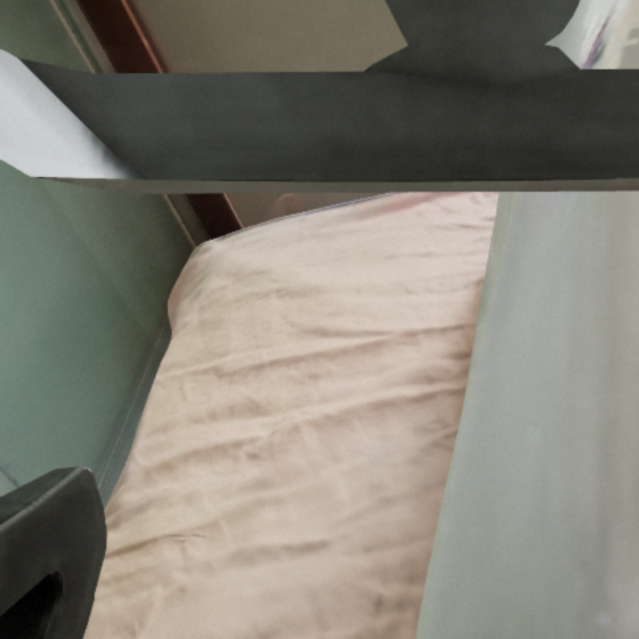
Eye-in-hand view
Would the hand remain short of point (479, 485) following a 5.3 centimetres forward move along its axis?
yes

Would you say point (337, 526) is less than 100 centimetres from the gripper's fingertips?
yes

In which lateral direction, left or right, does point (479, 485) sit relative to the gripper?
right

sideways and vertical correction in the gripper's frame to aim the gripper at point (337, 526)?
left 5.5 centimetres, then down 27.7 centimetres

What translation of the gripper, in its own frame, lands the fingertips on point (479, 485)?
right 1.5 centimetres, then down 7.4 centimetres, then forward 8.5 centimetres

